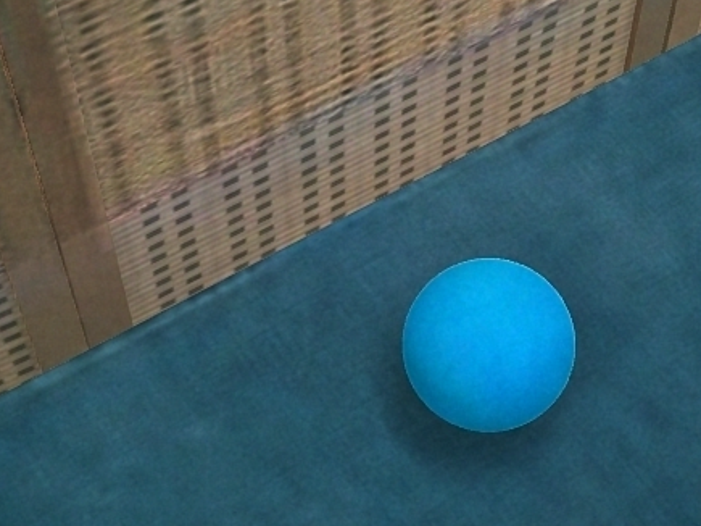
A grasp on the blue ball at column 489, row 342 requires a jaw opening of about 2.5 inches.
